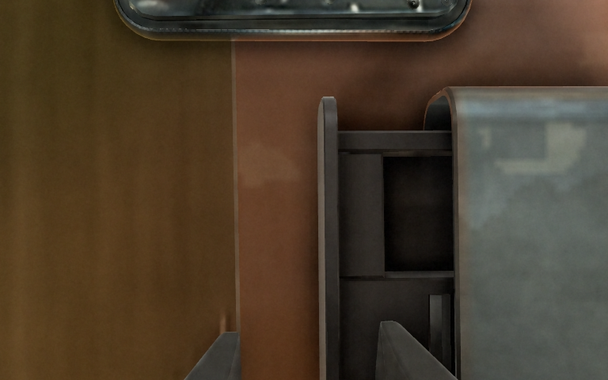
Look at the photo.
Operator: gripper axis vs pixel (x=226, y=100): inside 5 centimetres? True or false?
Robot: true
Operator: Relative to the hand, does pixel (x=82, y=309) fall on the left or right?
Robot: left
Operator: Figure out if the end effector must move up or down in its own image frame to point at pixel (x=307, y=112).
Robot: up
Operator: Project the fingertip-to-pixel (x=82, y=309) vector onto the approach axis: how long is it, in centimetres? Leave out the unit.
Robot: 2.5
Operator: How far forward until the jaws are level with pixel (x=307, y=112), in centimetres? Leave out the unit.
Robot: 4.5
